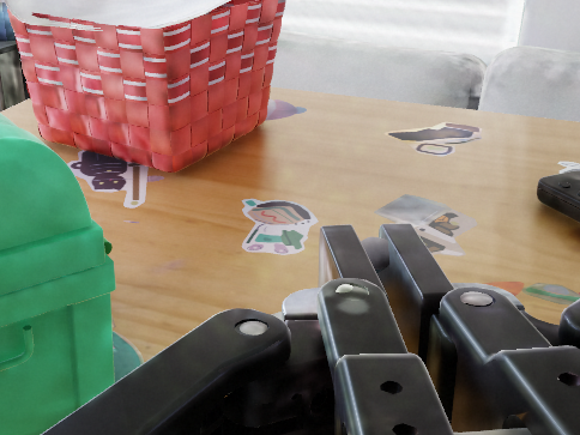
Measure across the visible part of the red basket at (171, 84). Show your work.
Real size ~ 15.7 cm
Edges: (28, 95), (271, 77)
Size in the image = sqrt((271 - 28)**2 + (95 - 77)**2) = 244 px
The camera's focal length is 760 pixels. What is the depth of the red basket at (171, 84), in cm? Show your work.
Depth = focal length * real size / size in the image = 760 * 15.7 / 244 = 48.9 cm
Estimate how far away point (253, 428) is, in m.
0.125
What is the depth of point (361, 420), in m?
0.091
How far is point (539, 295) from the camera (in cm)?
32.8
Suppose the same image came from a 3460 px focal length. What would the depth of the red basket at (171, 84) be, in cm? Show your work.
Depth = focal length * real size / size in the image = 3460 * 15.7 / 244 = 222.6 cm
